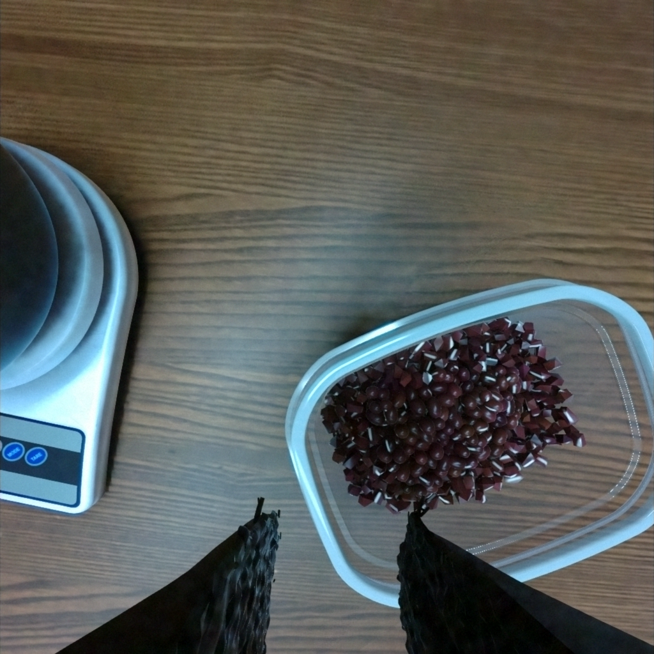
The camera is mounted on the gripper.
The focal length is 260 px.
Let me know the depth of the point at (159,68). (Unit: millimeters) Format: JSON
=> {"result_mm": 177}
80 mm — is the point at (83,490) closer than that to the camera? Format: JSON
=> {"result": false}
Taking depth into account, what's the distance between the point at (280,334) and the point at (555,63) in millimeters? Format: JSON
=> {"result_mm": 265}
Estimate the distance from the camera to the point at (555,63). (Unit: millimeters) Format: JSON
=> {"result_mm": 178}
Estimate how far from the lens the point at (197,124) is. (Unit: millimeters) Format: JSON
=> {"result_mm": 178}
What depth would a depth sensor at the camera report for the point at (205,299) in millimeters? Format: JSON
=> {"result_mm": 181}
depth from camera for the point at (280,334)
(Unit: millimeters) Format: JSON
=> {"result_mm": 182}
